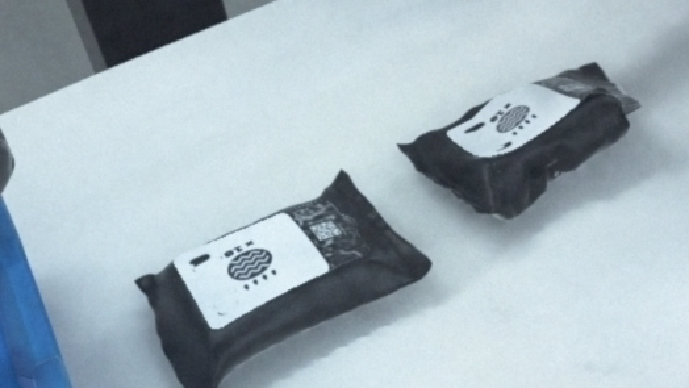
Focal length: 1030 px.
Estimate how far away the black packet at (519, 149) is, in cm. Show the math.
Actual size ≈ 12.0 cm
Edge pixels: (443, 187), (631, 96)
Size in the image = √((631 - 443)² + (187 - 96)²) = 209 px
Distance from the camera = focal length · actual size / size in the image = 1030 · 12.0 / 209 = 59.1 cm
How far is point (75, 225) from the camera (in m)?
0.608
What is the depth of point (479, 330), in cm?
50.6
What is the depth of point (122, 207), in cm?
61.4
